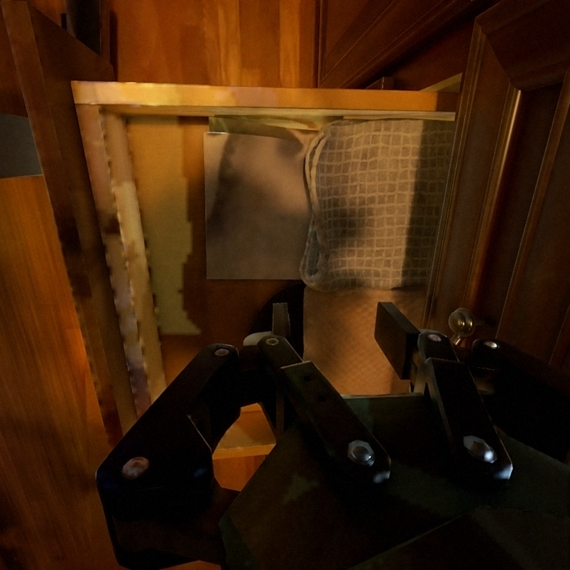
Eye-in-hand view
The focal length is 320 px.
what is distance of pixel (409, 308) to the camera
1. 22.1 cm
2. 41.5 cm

2

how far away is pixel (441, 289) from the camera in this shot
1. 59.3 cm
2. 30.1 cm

2

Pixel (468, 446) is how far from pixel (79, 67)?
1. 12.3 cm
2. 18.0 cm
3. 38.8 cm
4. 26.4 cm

3

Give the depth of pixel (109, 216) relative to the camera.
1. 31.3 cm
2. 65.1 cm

1

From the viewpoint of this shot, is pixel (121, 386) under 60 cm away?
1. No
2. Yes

2

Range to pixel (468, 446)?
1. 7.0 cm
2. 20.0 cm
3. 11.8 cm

1

